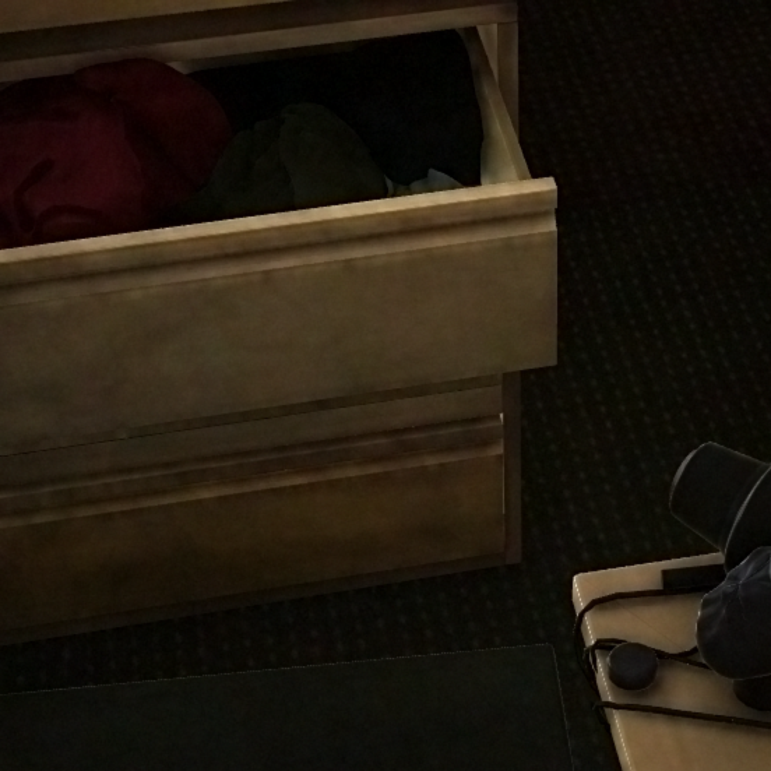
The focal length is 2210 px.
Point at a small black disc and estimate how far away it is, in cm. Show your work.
Location: (633, 669)
Endpoints: (607, 666), (657, 666)
Apparent size = 657 - 607 = 50 px
True size: about 3.3 cm
Distance = focal length * true size / apparent size = 2210 * 3.3 / 50 = 145.9 cm
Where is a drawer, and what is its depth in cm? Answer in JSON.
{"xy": [80, 369], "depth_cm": 192.9}
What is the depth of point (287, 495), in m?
2.432
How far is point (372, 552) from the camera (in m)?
2.520
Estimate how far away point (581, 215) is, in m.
3.104
